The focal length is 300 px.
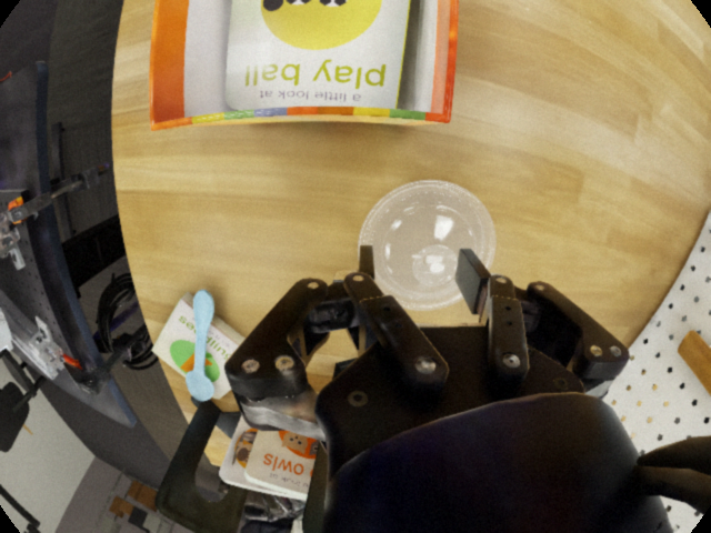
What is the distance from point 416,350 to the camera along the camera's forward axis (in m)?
0.077

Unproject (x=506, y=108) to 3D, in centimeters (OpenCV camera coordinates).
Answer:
(9.6, -10.1, 15.2)

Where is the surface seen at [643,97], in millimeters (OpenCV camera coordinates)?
(231, -136, 126)

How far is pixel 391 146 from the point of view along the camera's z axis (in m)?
0.170

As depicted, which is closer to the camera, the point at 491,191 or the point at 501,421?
the point at 501,421

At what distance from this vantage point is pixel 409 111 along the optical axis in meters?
0.079

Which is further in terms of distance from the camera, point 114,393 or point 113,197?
point 113,197

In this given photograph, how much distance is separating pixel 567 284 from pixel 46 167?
0.550 m

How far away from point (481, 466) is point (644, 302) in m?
0.345

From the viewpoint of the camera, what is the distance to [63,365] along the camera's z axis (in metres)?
0.297

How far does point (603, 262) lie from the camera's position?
193mm

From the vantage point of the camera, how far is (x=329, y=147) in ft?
0.567

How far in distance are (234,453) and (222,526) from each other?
102mm

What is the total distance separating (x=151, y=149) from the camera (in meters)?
0.174

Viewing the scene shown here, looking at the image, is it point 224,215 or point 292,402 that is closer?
point 292,402

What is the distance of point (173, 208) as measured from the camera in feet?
0.641
